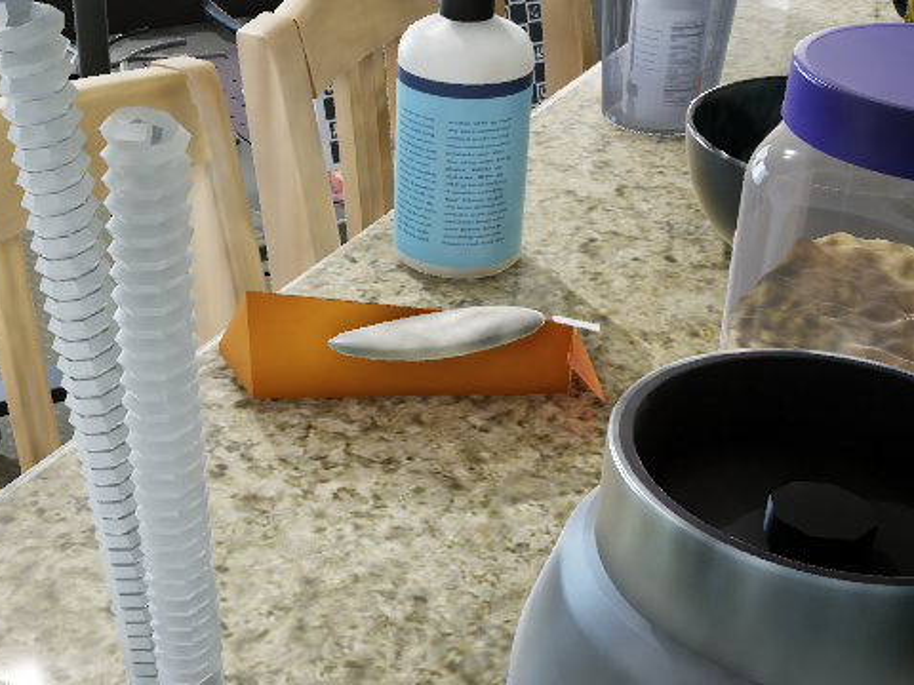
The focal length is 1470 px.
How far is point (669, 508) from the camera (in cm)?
38.1
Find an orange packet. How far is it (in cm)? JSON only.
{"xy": [288, 326], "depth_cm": 62.1}
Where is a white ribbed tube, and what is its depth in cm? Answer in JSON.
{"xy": [162, 625], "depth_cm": 28.3}
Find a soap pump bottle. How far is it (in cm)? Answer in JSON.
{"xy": [463, 143], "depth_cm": 71.3}
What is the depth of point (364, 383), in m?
0.642
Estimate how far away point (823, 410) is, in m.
0.463
